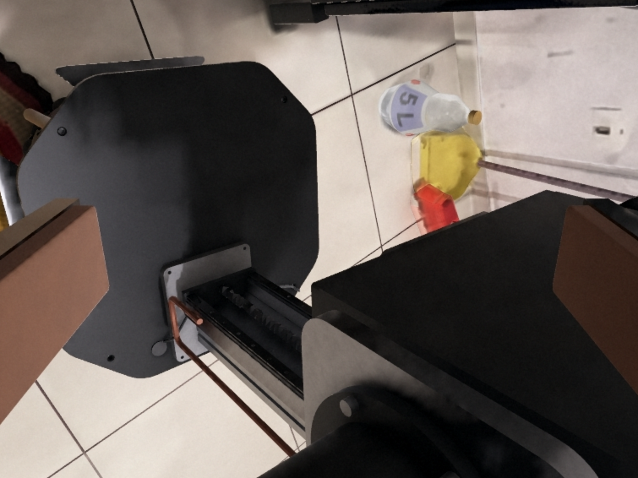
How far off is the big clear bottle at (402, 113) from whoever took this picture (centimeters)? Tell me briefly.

About 144.9 cm from the camera.

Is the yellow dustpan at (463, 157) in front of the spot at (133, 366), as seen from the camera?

no

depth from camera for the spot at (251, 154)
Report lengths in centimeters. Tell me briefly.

I'd estimate 95.3 cm.

